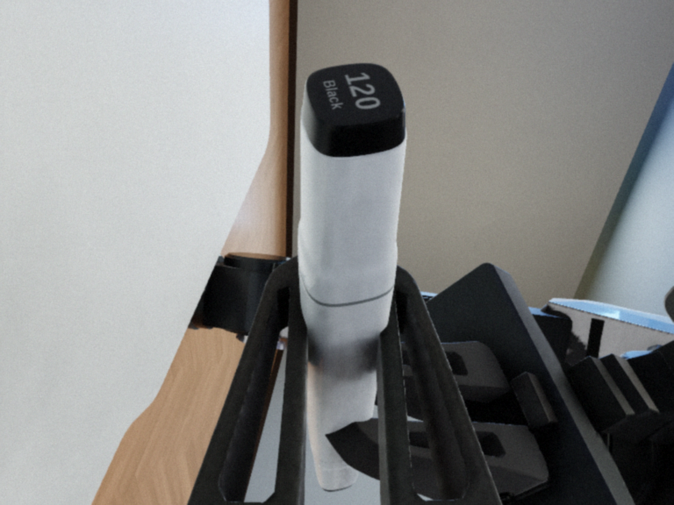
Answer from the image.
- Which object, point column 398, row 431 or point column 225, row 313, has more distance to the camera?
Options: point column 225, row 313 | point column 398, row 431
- point column 225, row 313
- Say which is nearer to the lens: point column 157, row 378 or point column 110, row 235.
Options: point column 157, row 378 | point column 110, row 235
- point column 110, row 235
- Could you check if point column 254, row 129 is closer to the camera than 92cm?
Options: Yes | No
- Yes
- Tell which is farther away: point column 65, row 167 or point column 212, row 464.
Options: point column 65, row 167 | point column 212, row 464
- point column 65, row 167
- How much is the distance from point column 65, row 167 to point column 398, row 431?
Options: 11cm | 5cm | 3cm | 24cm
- 24cm
